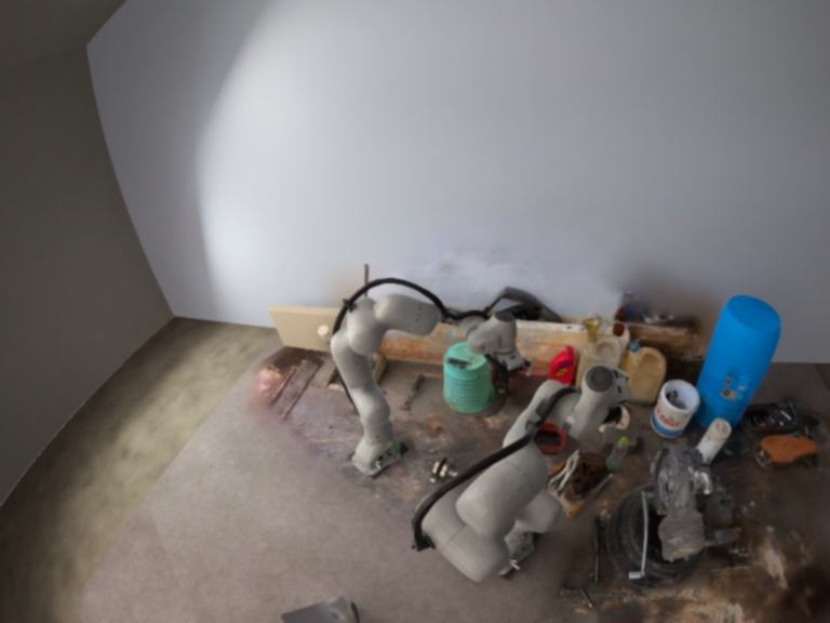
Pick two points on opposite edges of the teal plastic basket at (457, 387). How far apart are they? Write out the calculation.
True size ≈ 21.0 cm
Edges: (444, 376), (491, 376)
Apparent size = 491 - 444 = 47 px
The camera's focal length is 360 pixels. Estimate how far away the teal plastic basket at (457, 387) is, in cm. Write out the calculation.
Distance = focal length × true size / apparent size = 360 × 21.0 / 47 = 160.9 cm
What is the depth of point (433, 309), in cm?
110.7
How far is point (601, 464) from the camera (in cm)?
117.1
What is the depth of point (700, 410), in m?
1.23
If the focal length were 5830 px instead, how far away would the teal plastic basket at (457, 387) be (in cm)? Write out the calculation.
Distance = focal length × true size / apparent size = 5830 × 21.0 / 47 = 2604.9 cm
